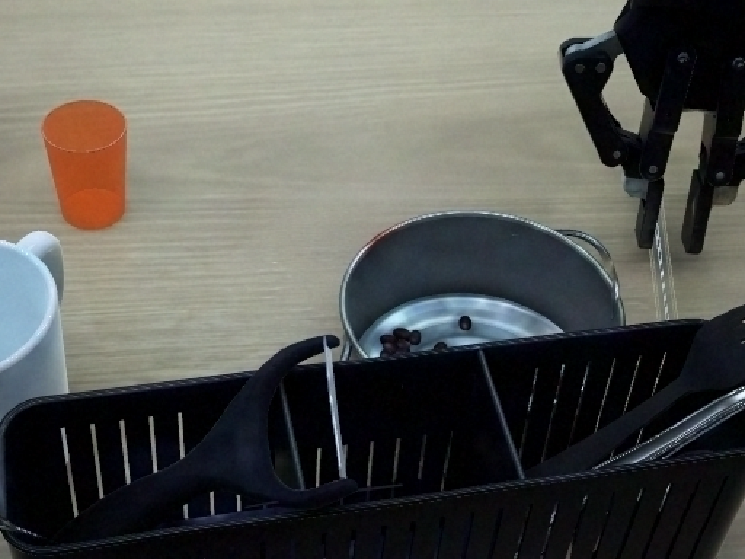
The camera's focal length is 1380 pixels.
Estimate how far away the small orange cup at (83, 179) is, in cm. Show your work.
Actual size ≈ 6.3 cm
Endpoints: (83, 100), (83, 229)
Size in the image = 229 - 100 = 129 px
Distance from the camera = focal length × actual size / size in the image = 1380 × 6.3 / 129 = 67.4 cm
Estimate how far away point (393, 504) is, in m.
0.43
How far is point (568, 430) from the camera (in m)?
0.53
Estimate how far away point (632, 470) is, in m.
0.45
